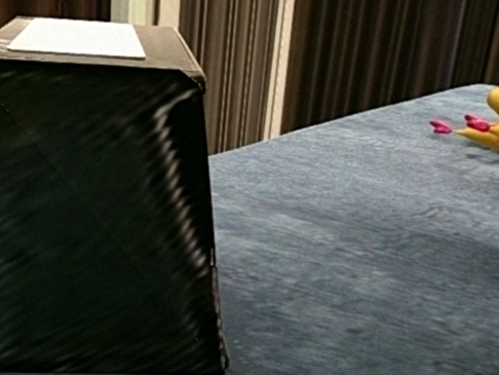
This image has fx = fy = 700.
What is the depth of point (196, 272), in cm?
22.9
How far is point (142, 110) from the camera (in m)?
0.209
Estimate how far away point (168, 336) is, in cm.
23.6
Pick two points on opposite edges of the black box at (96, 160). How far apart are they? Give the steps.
True span ≈ 12.6 cm
Edge pixels: (96, 21), (96, 373)
Apparent span = 373 − 21 = 352 px
